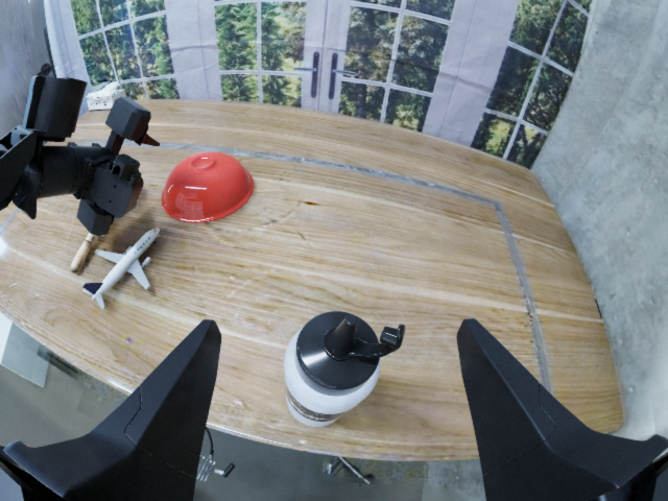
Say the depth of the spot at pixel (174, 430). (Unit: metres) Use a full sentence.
The camera is separated from the spot at pixel (174, 430) by 0.061 m.
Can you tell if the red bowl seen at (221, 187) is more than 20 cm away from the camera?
yes
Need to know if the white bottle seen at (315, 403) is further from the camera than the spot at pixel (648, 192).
no
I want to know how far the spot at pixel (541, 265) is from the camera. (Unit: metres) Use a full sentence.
From the lens, the spot at pixel (541, 265) is about 0.456 m away.
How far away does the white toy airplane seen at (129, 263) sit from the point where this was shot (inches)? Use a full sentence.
The white toy airplane seen at (129, 263) is at a depth of 12.8 in.
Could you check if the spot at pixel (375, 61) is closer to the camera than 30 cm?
no
